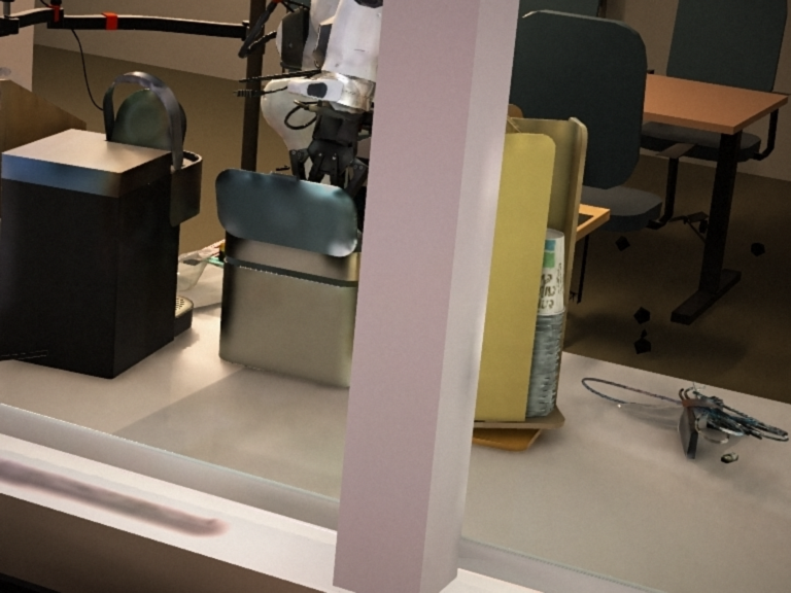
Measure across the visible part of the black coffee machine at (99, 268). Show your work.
Real size ≈ 43.8 cm
Edges: (97, 376), (103, 99)
Size in the image = sqrt((103 - 97)^2 + (376 - 99)^2) = 277 px
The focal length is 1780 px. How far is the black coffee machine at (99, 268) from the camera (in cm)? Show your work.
Distance = focal length * real size / size in the image = 1780 * 43.8 / 277 = 281.5 cm
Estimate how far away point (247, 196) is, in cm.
272.1
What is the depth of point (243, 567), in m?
1.899
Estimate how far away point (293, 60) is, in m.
3.213
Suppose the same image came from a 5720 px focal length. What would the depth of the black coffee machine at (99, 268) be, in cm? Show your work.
Distance = focal length * real size / size in the image = 5720 * 43.8 / 277 = 904.5 cm
